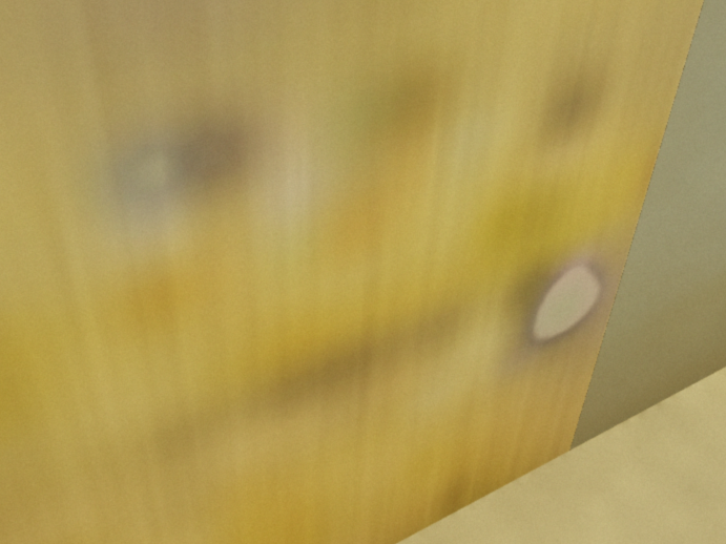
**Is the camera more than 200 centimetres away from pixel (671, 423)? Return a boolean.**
false

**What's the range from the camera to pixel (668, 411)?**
107.3 centimetres

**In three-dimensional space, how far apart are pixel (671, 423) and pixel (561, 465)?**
15.8 centimetres

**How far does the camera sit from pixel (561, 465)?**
101.0 centimetres

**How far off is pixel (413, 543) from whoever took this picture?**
93.4 centimetres

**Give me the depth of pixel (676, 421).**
106.2 centimetres

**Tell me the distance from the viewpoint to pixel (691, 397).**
109.1 centimetres

